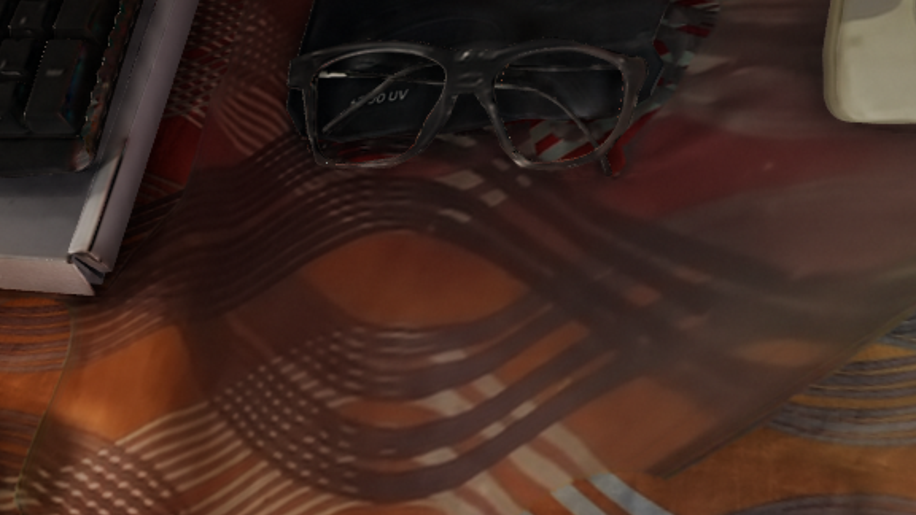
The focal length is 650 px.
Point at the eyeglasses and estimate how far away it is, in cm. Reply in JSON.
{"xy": [382, 115], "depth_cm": 26.6}
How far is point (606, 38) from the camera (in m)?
0.278
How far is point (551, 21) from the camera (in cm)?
28.4
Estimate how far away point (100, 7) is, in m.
0.270
